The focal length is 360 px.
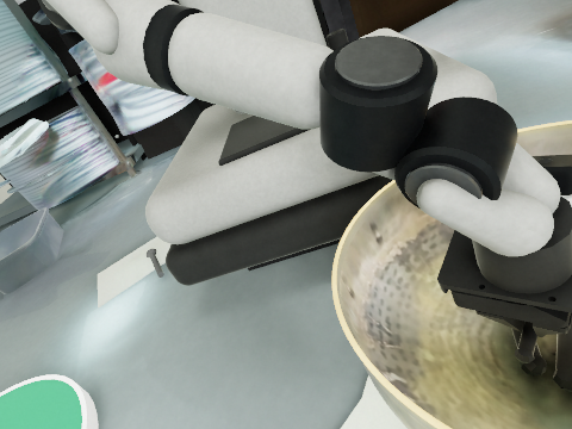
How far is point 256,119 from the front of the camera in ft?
1.863

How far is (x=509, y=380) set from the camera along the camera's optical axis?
327 millimetres

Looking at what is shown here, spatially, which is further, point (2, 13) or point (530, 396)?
point (2, 13)

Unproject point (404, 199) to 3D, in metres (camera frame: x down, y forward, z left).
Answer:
(-0.016, 0.416, -0.131)

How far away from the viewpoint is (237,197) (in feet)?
1.537

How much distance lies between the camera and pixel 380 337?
1.160 feet

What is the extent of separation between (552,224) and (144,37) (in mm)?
296

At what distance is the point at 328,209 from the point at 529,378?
26.4cm

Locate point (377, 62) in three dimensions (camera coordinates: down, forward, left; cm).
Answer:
(-8.2, 20.4, -4.9)

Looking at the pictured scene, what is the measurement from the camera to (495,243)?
8.77 inches

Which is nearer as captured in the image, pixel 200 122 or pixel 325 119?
pixel 325 119

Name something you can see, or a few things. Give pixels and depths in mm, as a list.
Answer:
- grey open bin (35, 249): 972 mm

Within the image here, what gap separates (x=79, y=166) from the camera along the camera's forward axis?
123.7cm

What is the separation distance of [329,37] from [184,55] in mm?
583

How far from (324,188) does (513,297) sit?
25.2 cm

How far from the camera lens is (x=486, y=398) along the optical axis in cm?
31.0

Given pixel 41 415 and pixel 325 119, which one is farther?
pixel 41 415

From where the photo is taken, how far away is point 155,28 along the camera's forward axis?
263 millimetres
